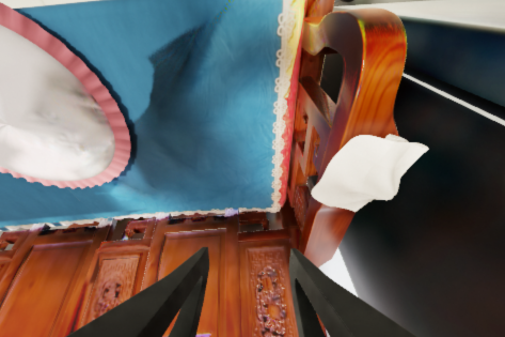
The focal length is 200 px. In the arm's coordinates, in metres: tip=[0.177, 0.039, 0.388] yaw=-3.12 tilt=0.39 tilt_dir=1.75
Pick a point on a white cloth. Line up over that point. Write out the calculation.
White cloth: pixel (348, 173)
Where the gripper would land: (240, 65)
Gap right in the picture ≈ 0.134 m
Gap up in the picture ≈ -0.060 m
Picture right, in the arm's axes = (cos(yaw), sin(yaw)) = (cos(-3.12), sin(-3.12)) = (-1.000, -0.022)
Picture up, in the arm's axes = (-sin(yaw), cos(yaw)) = (0.022, -1.000)
Move = gap right * picture right + gap up * picture up = 0.134 * (-1.000, -0.022) + (-0.060) * (0.022, -1.000) = (-0.135, 0.057) m
Target = tip + move = (0.177, 0.039) + (-0.135, 0.057) = (0.042, 0.096) m
Length of the move = sqrt((-0.135)^2 + 0.057^2) = 0.147 m
Already lined up (within 0.02 m)? 0.147 >= 0.02, so no
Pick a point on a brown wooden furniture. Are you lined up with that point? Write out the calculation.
Brown wooden furniture: pixel (372, 92)
Where the gripper would land: (240, 65)
Gap right in the picture ≈ 0.135 m
Gap up in the picture ≈ 0.033 m (as if seen from straight overhead; perspective puts the point's pixel below the landing spot)
Picture right, in the arm's axes = (cos(yaw), sin(yaw)) = (cos(-3.12), sin(-3.12)) = (-1.000, -0.022)
Picture up, in the arm's axes = (-sin(yaw), cos(yaw)) = (0.022, -1.000)
Move = gap right * picture right + gap up * picture up = 0.135 * (-1.000, -0.022) + 0.033 * (0.022, -1.000) = (-0.134, -0.036) m
Target = tip + move = (0.177, 0.039) + (-0.134, -0.036) = (0.043, 0.003) m
Length of the move = sqrt((-0.134)^2 + (-0.036)^2) = 0.139 m
Lined up (within 0.02 m)? 0.139 >= 0.02, so no
